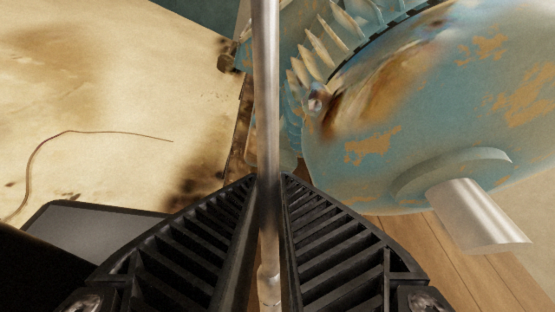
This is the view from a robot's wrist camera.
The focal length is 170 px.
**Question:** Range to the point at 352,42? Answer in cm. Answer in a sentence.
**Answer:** The depth of the point at 352,42 is 15 centimetres.

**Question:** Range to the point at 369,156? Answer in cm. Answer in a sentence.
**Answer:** The depth of the point at 369,156 is 15 centimetres.

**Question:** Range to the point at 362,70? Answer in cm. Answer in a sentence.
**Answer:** The depth of the point at 362,70 is 13 centimetres.

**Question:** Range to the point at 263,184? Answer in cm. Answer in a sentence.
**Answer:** The depth of the point at 263,184 is 6 centimetres.

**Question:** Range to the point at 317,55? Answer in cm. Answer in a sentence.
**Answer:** The depth of the point at 317,55 is 20 centimetres.

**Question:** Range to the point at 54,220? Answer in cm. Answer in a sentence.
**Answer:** The depth of the point at 54,220 is 58 centimetres.

